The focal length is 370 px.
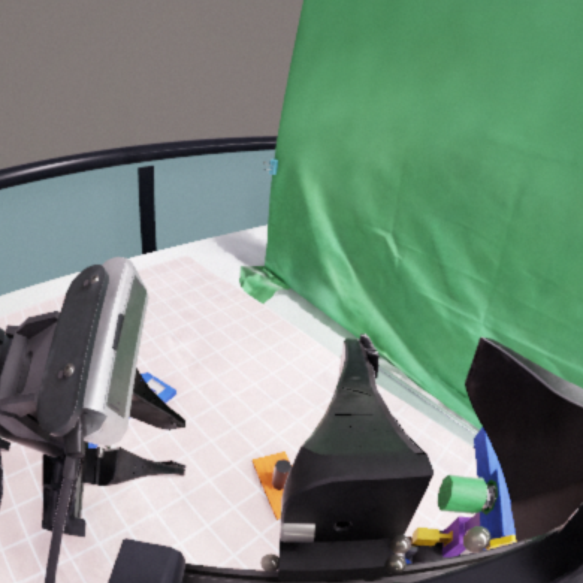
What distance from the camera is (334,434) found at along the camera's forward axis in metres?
0.06

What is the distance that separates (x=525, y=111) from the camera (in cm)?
37.5

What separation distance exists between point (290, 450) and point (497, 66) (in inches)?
23.41

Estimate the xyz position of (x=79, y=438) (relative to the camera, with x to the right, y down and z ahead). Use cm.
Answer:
(-7.5, 5.3, 10.9)

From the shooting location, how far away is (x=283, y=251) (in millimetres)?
795

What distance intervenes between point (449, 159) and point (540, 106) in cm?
15.7

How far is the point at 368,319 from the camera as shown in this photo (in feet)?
2.09

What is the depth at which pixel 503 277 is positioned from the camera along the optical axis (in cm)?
46.0

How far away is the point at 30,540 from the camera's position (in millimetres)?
276

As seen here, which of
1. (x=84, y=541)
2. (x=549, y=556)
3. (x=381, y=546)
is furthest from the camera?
(x=84, y=541)

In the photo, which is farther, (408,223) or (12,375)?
(408,223)

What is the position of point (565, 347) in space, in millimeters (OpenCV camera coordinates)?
(379, 78, 408)

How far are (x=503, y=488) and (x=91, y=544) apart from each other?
0.40 metres

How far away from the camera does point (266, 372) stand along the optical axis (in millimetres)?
585

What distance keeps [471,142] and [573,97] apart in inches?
6.42

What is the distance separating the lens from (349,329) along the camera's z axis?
699 mm

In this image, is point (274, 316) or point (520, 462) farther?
point (274, 316)

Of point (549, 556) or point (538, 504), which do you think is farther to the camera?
point (538, 504)

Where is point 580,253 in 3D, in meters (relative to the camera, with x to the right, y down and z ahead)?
(0.370, -0.048, 0.369)

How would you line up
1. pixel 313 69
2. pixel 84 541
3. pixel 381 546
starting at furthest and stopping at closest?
pixel 313 69
pixel 84 541
pixel 381 546

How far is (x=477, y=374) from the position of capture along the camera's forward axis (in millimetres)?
117

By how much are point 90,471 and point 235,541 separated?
9.86 inches

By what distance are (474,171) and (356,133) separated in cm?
21.4
